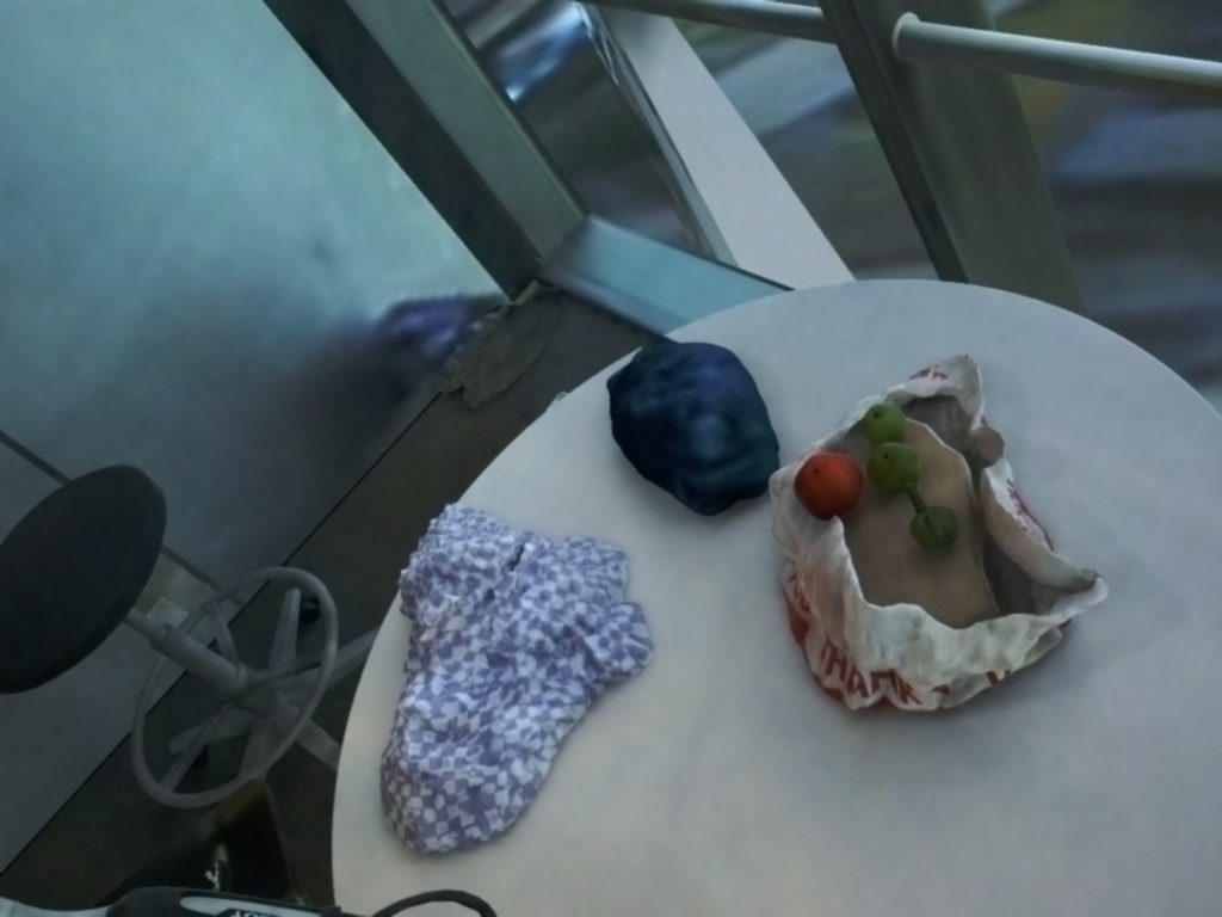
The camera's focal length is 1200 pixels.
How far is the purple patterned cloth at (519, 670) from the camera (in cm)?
138.1
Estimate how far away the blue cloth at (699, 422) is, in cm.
135.4
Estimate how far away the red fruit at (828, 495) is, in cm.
113.0
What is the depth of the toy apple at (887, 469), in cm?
108.9
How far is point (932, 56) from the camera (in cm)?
132.4
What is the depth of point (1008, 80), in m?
1.499
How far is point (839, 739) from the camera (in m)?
1.102
